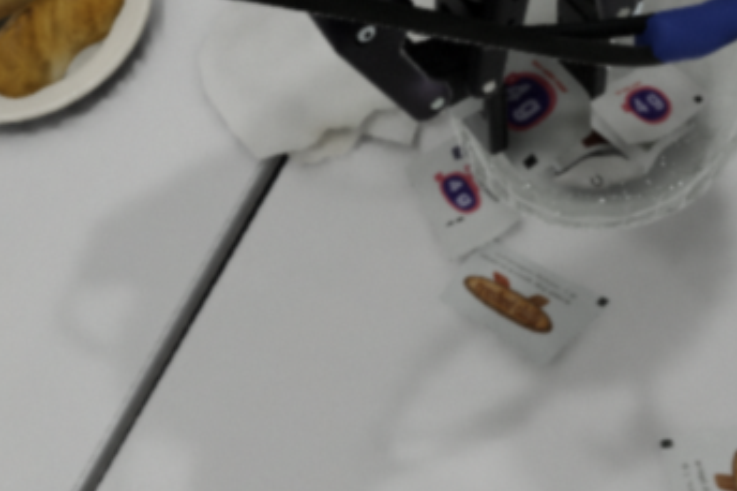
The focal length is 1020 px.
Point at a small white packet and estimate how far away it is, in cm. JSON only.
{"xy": [534, 299], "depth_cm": 44.1}
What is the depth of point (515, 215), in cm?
46.1
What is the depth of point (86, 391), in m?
0.47
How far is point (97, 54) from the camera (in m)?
0.55
